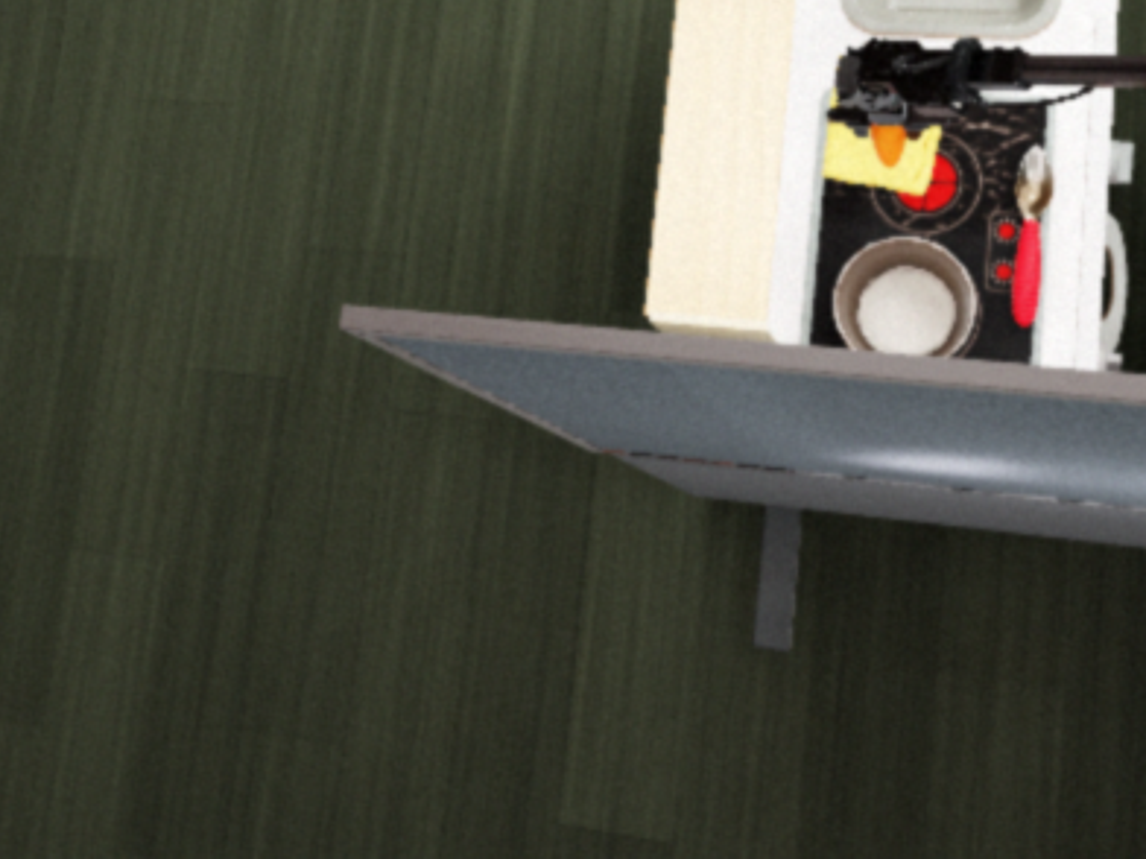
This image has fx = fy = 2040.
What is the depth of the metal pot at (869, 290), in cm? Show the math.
Real size: about 11.7 cm
Edge pixels: (833, 296), (975, 296)
Apparent size = 975 - 833 = 142 px
Distance from the camera = focal length * real size / apparent size = 2040 * 11.7 / 142 = 168.1 cm
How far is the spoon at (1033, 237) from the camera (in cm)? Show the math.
Real size: about 15.6 cm
Edge pixels: (1029, 323), (1038, 146)
Apparent size = sqrt((1038 - 1029)^2 + (323 - 146)^2) = 177 px
Distance from the camera = focal length * real size / apparent size = 2040 * 15.6 / 177 = 179.8 cm
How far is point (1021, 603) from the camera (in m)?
2.19
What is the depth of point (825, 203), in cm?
184.3
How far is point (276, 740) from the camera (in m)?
2.44
